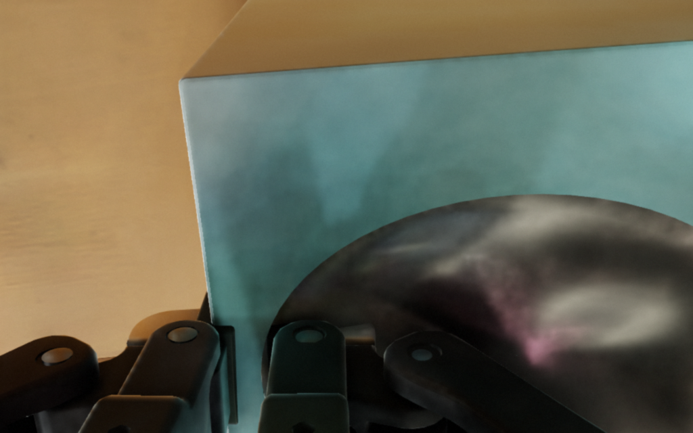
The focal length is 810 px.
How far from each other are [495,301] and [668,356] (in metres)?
0.034

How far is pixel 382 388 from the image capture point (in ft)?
0.418

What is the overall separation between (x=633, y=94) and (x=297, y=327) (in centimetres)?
6.5

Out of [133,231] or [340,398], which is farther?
[133,231]

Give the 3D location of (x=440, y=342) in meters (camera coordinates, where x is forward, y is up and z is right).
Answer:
(0.128, -0.020, 0.015)

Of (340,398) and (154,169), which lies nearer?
(340,398)

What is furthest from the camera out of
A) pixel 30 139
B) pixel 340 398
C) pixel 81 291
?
pixel 81 291

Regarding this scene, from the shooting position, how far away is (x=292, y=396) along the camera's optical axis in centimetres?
10.9

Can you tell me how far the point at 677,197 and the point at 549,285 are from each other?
0.026 m

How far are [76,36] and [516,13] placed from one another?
166 mm

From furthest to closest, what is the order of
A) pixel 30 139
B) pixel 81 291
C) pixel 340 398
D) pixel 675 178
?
1. pixel 81 291
2. pixel 30 139
3. pixel 675 178
4. pixel 340 398

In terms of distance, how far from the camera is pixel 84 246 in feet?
0.976

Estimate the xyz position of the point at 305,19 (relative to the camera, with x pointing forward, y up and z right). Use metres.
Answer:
(0.170, 0.041, -0.009)

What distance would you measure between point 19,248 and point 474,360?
223 millimetres

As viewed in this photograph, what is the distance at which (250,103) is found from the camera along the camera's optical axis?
0.125 metres

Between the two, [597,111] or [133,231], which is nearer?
[597,111]

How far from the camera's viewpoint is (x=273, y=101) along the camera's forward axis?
0.125 meters

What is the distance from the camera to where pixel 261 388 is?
144 millimetres

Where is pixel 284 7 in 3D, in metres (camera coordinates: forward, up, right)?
(0.191, 0.049, -0.015)

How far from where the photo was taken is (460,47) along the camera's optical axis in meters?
0.129

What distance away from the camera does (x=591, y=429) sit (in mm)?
109

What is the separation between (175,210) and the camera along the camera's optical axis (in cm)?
29.2

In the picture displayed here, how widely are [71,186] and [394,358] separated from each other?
0.198 metres
